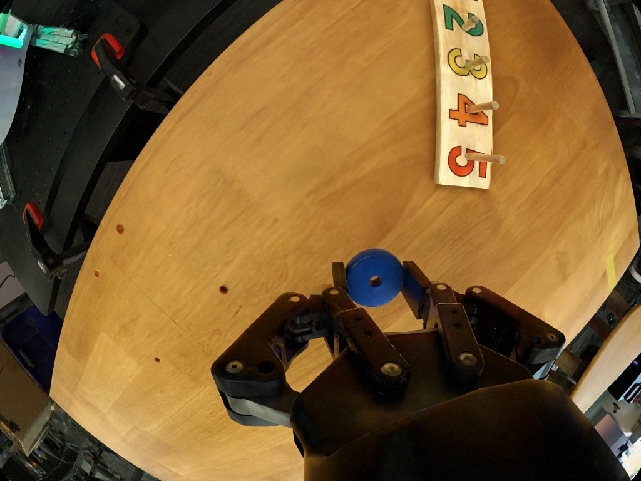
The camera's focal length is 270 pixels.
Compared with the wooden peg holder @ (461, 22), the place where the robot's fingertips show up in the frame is lower.
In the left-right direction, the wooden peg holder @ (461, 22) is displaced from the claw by 93 mm to the right.
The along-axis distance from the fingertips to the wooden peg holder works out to 58 mm.
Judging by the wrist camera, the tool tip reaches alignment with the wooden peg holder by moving up.
